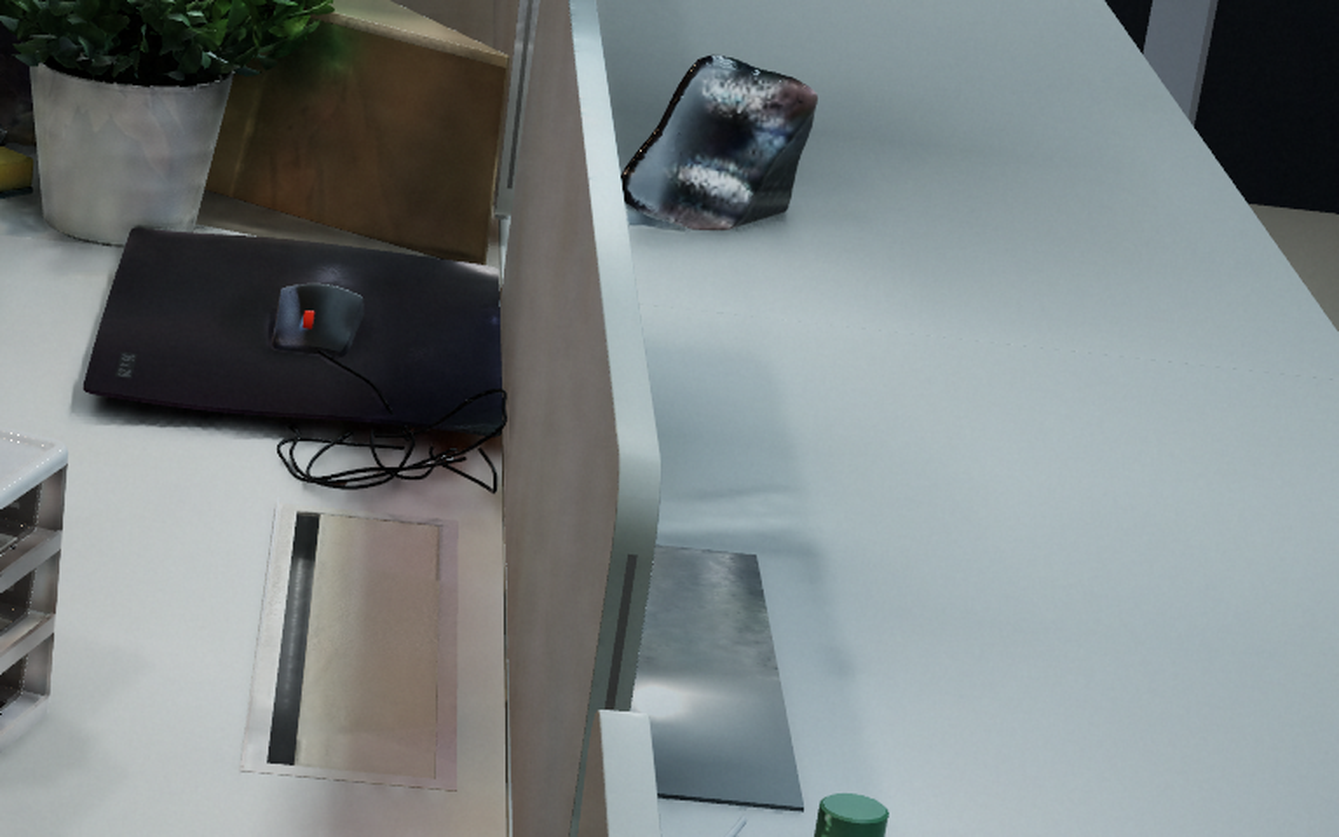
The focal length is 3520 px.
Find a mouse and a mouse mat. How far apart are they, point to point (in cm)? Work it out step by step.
Mouse: at (325, 319), depth ≈ 252.4 cm
Mouse mat: at (443, 314), depth ≈ 263.1 cm
Difference in the image plane ≈ 7.9 cm
Depth difference = 263.1 - 252.4 = 10.7 cm
Total distance = √(difference in the image plane² + depth difference²) = √(7.9² + 10.7²) = 13.3 cm
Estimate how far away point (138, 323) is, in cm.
252.3
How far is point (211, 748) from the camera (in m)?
1.945
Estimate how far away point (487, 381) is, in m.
2.498
